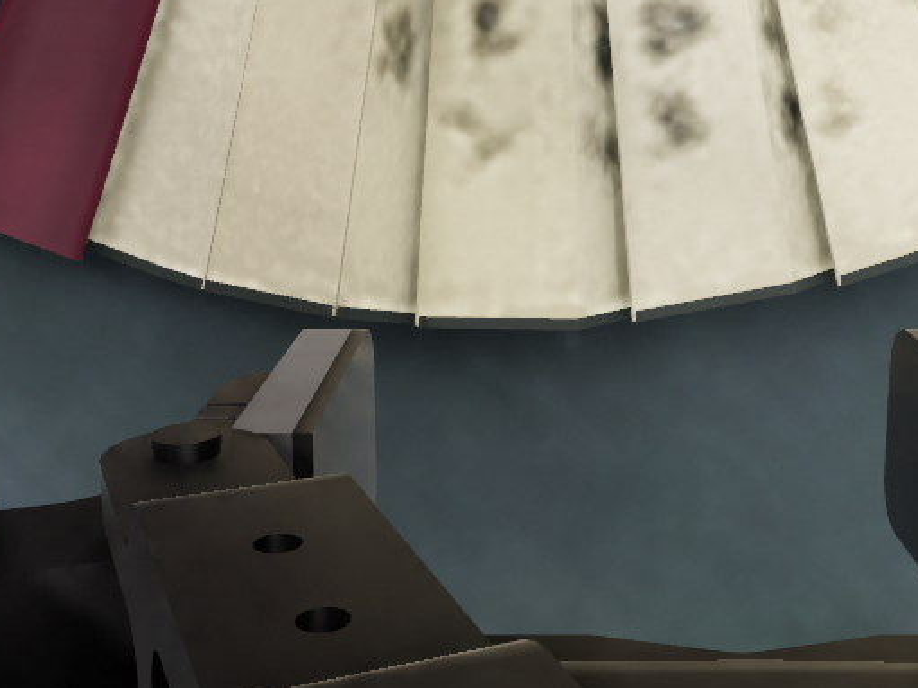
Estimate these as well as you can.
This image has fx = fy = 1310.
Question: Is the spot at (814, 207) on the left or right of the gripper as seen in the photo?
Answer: right

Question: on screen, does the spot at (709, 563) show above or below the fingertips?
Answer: below

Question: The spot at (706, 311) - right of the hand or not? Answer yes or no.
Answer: yes

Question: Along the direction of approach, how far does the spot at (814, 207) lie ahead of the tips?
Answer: 13.3 centimeters

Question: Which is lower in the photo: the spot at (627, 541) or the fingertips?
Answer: the spot at (627, 541)

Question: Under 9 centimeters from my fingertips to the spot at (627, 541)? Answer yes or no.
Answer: no

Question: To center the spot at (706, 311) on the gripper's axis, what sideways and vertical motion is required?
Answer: 2.8 centimeters right and 2.1 centimeters down

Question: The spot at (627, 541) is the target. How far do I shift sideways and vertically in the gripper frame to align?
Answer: 1.1 centimeters right and 6.9 centimeters down

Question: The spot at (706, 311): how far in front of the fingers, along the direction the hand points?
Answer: 14.2 centimeters

